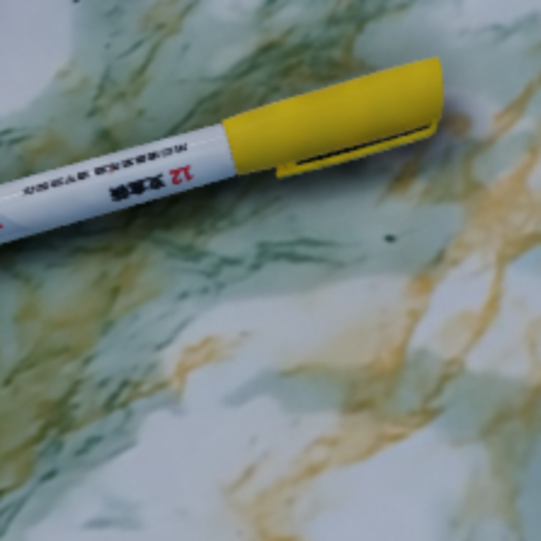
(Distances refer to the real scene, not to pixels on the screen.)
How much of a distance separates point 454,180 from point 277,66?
41mm

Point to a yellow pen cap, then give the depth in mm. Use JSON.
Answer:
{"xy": [285, 139], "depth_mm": 217}

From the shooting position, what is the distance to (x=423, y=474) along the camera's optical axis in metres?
0.21

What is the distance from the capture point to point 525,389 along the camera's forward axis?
8.45 inches

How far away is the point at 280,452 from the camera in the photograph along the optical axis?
0.21 meters

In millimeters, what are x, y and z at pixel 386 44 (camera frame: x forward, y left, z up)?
(234, -23, 44)

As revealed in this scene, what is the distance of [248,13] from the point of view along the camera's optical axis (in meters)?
0.24

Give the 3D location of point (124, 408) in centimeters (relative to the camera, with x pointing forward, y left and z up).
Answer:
(21.7, 2.6, -2.4)

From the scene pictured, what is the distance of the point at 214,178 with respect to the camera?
0.22m

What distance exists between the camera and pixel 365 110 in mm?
217

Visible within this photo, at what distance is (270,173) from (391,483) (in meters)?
0.06

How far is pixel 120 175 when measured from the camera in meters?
0.22

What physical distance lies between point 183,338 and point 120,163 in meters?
0.03

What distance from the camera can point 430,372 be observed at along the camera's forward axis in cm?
21.6
